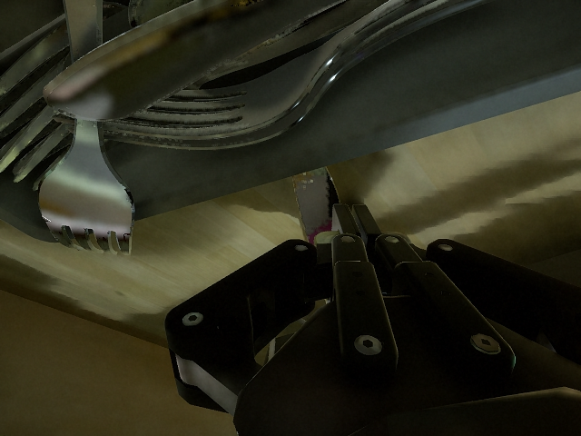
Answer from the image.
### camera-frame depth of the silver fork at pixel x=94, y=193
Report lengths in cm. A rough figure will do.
10 centimeters

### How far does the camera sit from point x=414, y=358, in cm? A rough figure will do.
8 centimeters

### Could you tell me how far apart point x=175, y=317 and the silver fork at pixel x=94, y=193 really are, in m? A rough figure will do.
0.05 meters

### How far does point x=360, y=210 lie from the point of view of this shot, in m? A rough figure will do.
0.16 meters

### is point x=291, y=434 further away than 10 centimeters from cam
No

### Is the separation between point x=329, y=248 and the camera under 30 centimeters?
Yes

